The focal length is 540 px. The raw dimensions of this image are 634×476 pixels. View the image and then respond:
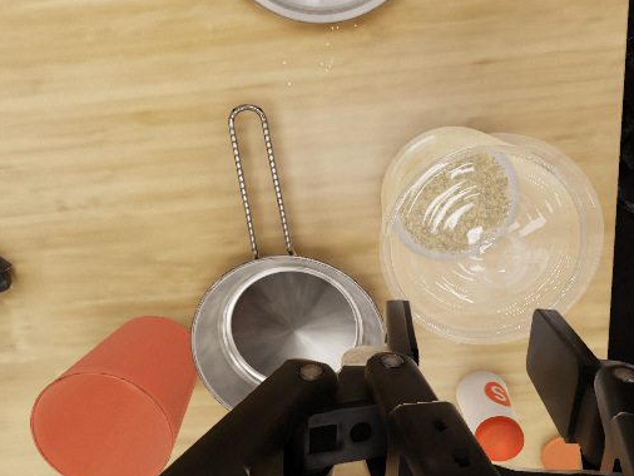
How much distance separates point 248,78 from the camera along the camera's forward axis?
1.000 feet

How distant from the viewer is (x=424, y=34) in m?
0.290

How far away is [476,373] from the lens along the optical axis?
347mm

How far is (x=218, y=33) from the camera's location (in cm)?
29.9

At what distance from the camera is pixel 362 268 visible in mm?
335

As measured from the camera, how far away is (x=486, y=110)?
0.983 ft

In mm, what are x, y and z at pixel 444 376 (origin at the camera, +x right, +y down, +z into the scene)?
(85, 93, 354)

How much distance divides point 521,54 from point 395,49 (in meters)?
0.069

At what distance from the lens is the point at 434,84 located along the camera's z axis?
298 millimetres

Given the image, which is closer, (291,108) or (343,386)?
(343,386)

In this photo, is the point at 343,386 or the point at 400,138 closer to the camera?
the point at 343,386

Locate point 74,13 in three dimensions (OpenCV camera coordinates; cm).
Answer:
(-13.2, -12.3, 30.2)

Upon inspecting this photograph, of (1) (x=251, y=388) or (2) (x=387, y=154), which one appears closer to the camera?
(2) (x=387, y=154)

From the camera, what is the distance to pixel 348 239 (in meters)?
0.330

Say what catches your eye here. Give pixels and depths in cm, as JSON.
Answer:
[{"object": "orange-red cup", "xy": [87, 437], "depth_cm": 32.2}, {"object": "white shaker", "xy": [483, 407], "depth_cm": 31.8}, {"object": "silver pan", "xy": [318, 322], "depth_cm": 34.7}, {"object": "clear lid", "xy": [505, 204], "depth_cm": 21.1}]

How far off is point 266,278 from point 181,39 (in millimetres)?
147

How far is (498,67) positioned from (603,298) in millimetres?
159

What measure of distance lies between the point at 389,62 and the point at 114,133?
164 millimetres
